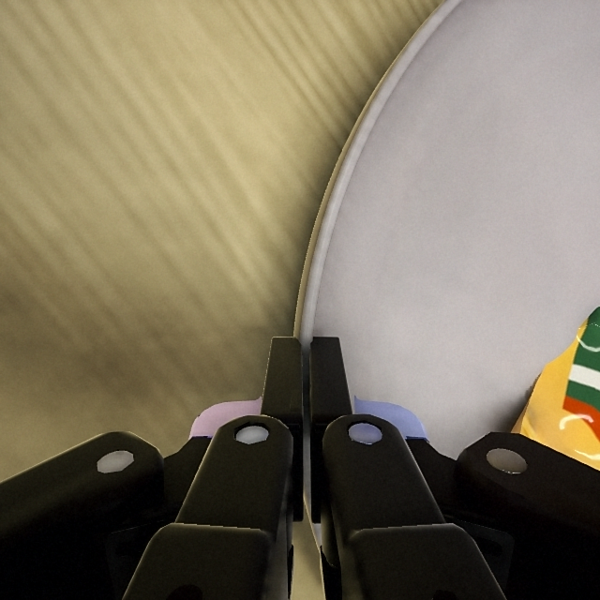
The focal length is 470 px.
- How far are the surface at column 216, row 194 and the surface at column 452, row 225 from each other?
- Roughly 6.7 cm
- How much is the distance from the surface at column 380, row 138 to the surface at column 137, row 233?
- Roughly 6.4 cm
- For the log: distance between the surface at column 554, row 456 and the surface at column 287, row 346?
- Roughly 5.7 cm
